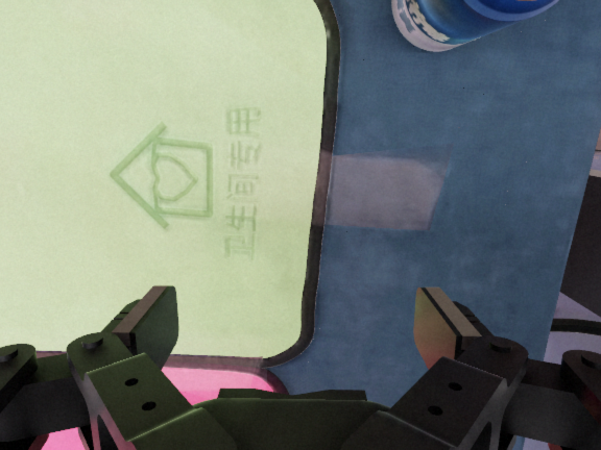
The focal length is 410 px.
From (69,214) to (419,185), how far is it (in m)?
0.259

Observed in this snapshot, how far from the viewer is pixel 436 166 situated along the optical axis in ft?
1.004

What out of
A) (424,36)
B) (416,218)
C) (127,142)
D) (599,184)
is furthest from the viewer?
(599,184)

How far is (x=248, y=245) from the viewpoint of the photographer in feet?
1.019

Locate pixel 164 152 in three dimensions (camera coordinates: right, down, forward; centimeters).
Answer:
(-9.7, -5.1, 28.9)

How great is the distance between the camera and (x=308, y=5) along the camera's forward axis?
0.271 meters

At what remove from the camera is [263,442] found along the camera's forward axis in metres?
0.072

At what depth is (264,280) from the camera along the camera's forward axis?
0.319m

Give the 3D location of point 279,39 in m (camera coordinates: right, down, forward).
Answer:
(-0.014, -0.124, 0.275)

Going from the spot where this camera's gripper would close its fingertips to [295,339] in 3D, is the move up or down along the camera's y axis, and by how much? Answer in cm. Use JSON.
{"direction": "down", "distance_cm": 6.3}

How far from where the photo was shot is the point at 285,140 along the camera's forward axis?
0.958 feet

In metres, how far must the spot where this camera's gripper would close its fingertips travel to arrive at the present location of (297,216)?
0.157

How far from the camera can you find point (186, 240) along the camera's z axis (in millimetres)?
307

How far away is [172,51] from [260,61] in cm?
5.9

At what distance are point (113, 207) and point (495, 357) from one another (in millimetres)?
274

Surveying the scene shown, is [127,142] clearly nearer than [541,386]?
No

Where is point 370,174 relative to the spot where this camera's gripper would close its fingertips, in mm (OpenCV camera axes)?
(53, -67, 151)

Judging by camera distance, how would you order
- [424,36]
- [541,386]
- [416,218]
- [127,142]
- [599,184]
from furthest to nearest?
[599,184] → [416,218] → [127,142] → [424,36] → [541,386]

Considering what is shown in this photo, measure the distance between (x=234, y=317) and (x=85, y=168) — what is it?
15.6cm

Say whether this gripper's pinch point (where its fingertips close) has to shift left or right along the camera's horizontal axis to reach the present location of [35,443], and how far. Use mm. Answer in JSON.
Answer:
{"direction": "left", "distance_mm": 61}

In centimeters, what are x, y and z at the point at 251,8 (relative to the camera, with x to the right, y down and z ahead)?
(-3.2, -14.1, 26.9)

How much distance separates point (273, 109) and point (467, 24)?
130 millimetres

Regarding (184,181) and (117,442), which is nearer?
(117,442)

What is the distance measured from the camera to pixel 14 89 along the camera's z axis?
0.894ft

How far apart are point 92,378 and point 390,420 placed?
0.057 m

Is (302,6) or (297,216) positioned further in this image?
(297,216)

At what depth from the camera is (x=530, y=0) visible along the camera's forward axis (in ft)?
0.583
